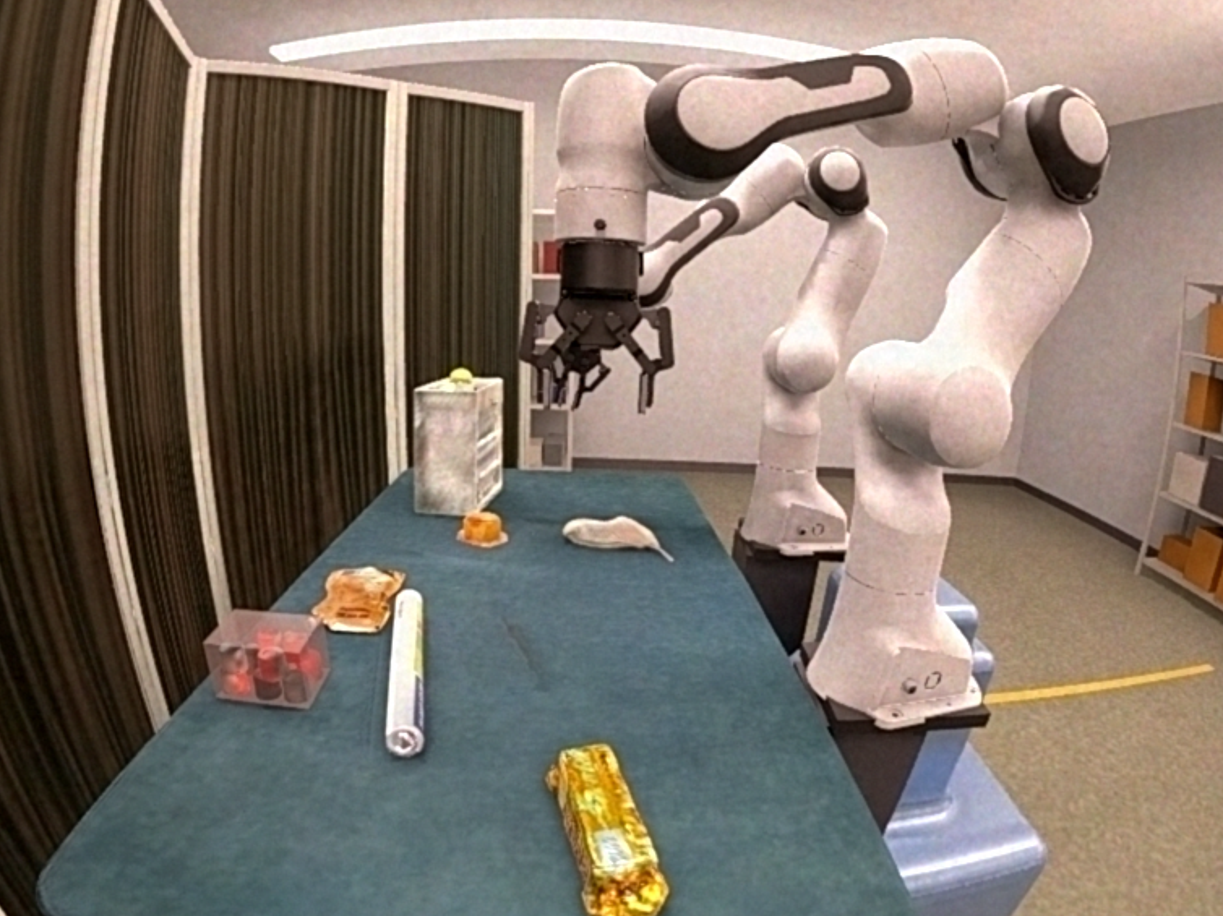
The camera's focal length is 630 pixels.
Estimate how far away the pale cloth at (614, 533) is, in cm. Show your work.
True size: about 16.1 cm
Endpoints: (567, 524), (656, 541)
Apparent size = sqrt((656 - 567)^2 + (541 - 524)^2) = 91 px
Distance = focal length * true size / apparent size = 630 * 16.1 / 91 = 111.5 cm
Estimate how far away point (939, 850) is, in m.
0.750
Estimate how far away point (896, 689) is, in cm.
57.7
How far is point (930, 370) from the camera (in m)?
0.469
